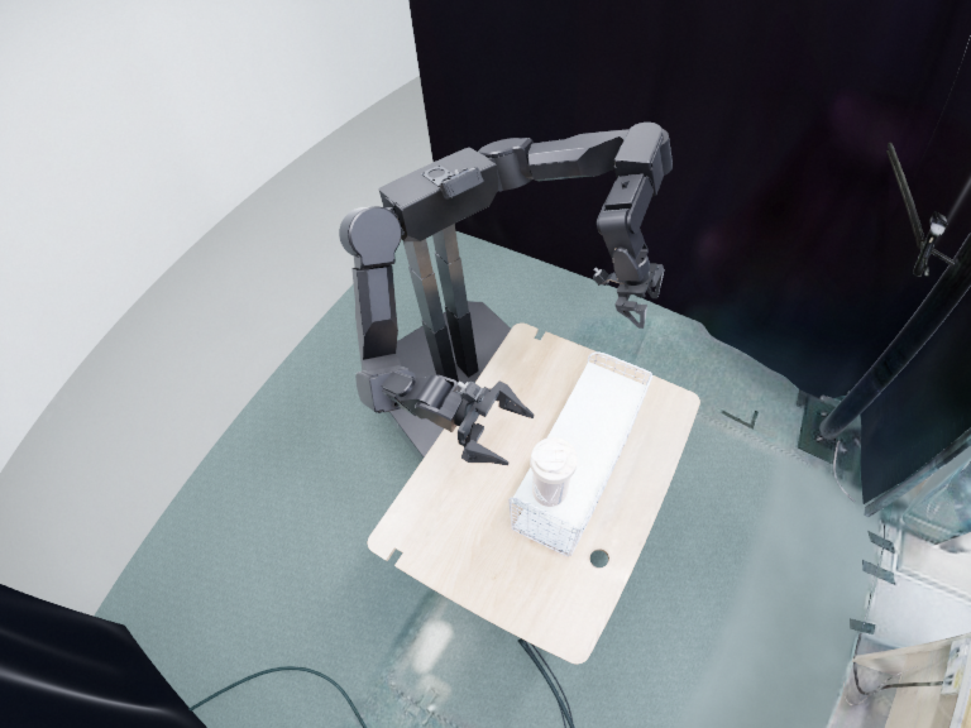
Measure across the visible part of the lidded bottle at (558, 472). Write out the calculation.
Actual size ≈ 7.3 cm
Endpoints: (532, 472), (575, 472)
Size in pixels = 575 - 532 = 43 px
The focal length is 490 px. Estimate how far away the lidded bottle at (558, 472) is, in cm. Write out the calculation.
Distance = focal length * actual size / size in pixels = 490 * 7.3 / 43 = 83.2 cm
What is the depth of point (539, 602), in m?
1.017
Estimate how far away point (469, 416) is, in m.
0.840
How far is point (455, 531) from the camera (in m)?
1.131
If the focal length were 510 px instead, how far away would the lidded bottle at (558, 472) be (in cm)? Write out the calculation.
Distance = focal length * actual size / size in pixels = 510 * 7.3 / 43 = 86.6 cm
